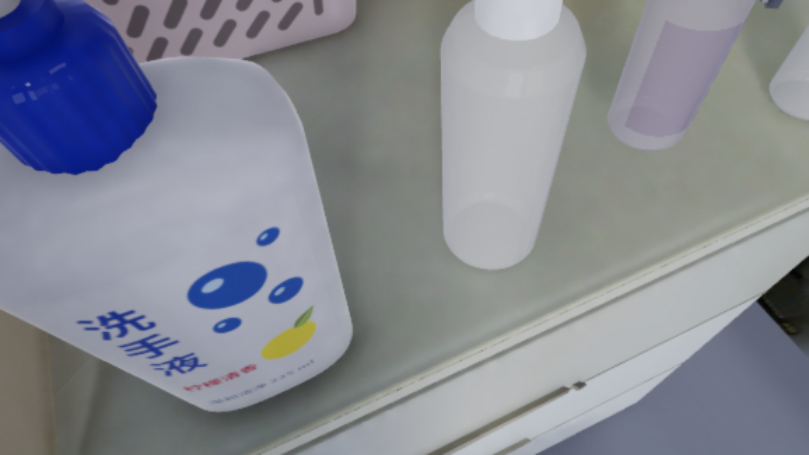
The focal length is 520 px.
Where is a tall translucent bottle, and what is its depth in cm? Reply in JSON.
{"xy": [514, 160], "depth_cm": 17.6}
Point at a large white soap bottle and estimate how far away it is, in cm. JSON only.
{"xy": [140, 269], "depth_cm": 12.1}
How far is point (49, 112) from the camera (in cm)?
9.4
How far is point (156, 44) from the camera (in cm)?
30.7
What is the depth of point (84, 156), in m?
0.104
